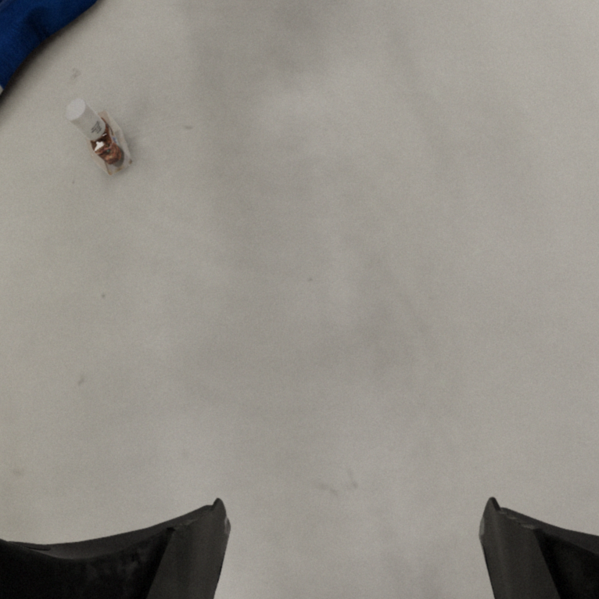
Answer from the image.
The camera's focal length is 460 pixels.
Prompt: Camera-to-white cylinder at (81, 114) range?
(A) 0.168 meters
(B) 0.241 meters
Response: (B) 0.241 meters

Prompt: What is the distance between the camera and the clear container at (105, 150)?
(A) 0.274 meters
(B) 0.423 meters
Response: (A) 0.274 meters

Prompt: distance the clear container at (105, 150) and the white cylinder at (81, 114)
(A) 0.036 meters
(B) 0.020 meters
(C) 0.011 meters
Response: (A) 0.036 meters

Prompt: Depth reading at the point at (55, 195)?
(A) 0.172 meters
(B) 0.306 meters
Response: (B) 0.306 meters

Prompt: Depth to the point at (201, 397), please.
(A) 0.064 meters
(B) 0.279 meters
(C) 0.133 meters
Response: (B) 0.279 meters

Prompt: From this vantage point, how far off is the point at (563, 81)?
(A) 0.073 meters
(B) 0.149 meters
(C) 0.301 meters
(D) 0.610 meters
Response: (C) 0.301 meters

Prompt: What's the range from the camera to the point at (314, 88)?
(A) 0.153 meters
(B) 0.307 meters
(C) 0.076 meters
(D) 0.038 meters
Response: (B) 0.307 meters

